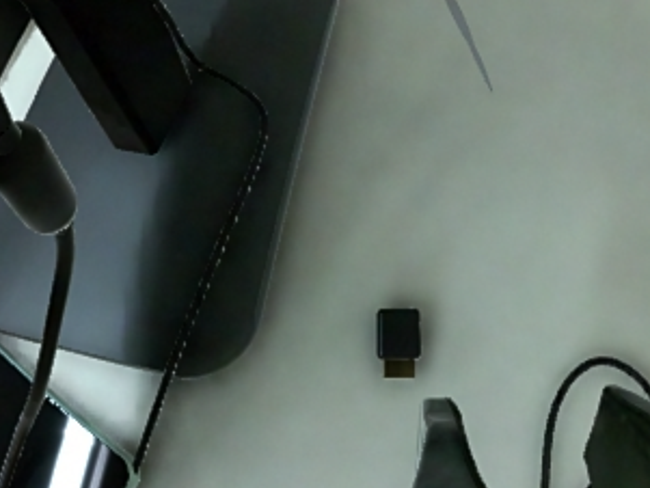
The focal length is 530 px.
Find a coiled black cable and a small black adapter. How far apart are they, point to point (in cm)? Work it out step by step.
Coiled black cable: pixel (646, 387), depth: about 18.4 cm
Small black adapter: pixel (404, 322), depth: about 19.7 cm
Gap across the image: about 10.3 cm
Depth gap = 19.7 - 18.4 = 1.3 cm
Total distance = sqrt(gap across the image^2 + depth gap^2) = sqrt(10.3^2 + 1.3^2) = 10.4 cm
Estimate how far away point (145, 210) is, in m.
0.22
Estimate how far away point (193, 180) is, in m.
0.22
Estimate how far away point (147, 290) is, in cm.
20.9
